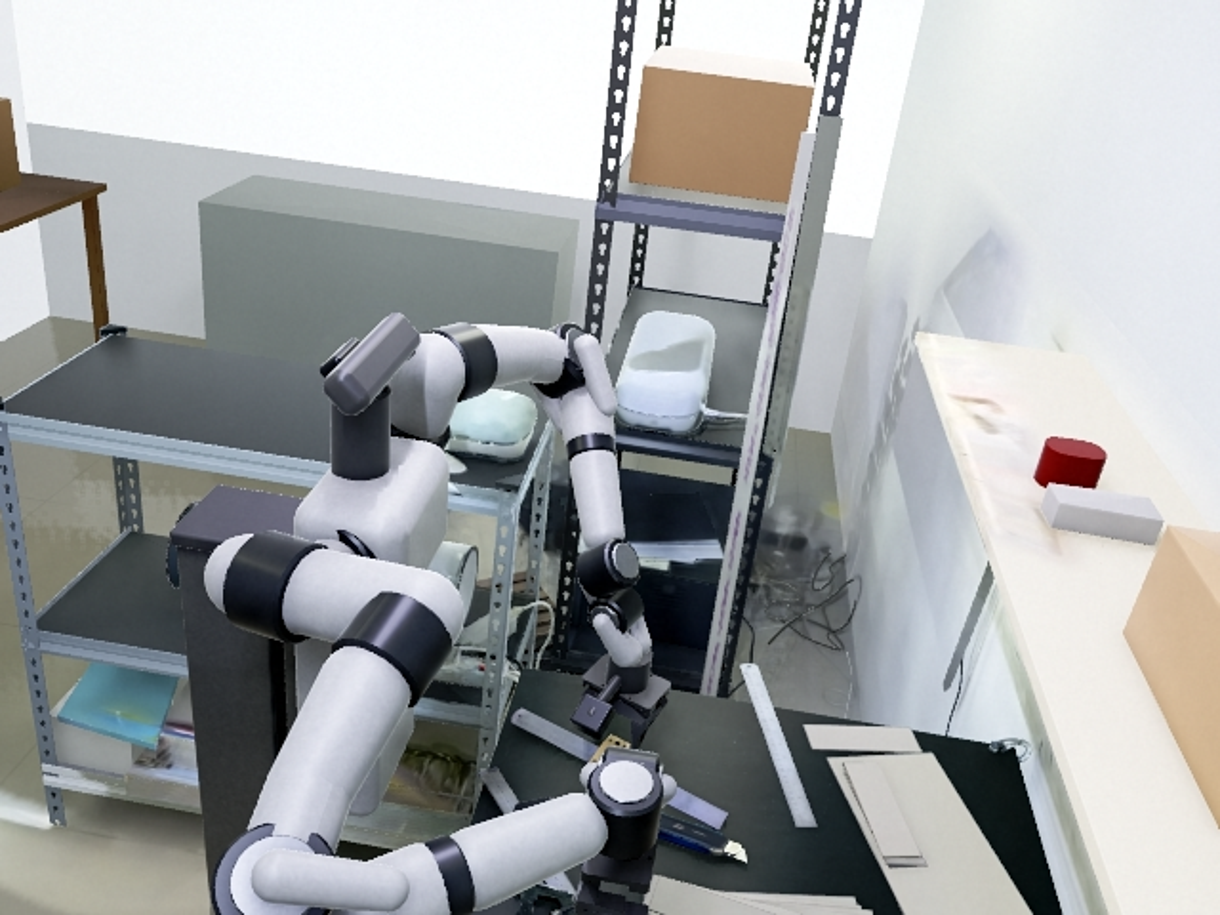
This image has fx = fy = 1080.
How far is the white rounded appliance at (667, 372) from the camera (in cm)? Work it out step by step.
Actual span ≈ 18.2 cm
Endpoints: (621, 366), (708, 378)
Span in the image = √((708 - 621)² + (378 - 366)²) = 88 px
Depth = focal length · actual span / span in the image = 1080 · 18.2 / 88 = 223.4 cm
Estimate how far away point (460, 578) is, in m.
2.095
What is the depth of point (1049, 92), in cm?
201.5
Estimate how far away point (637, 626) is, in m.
1.374
